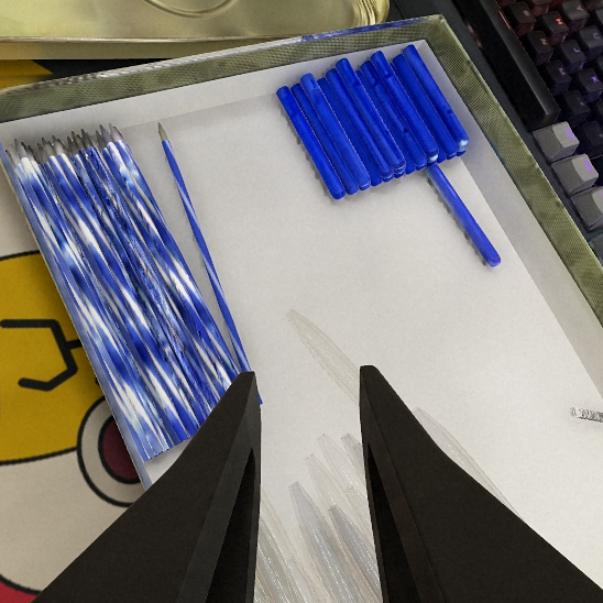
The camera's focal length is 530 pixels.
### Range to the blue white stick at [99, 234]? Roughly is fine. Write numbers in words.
Eighteen centimetres

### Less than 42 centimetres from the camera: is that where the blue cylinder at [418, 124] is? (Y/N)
Y

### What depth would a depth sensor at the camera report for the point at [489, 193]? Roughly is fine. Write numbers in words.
Twenty-six centimetres

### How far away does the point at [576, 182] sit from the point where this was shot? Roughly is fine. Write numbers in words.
Twenty-five centimetres

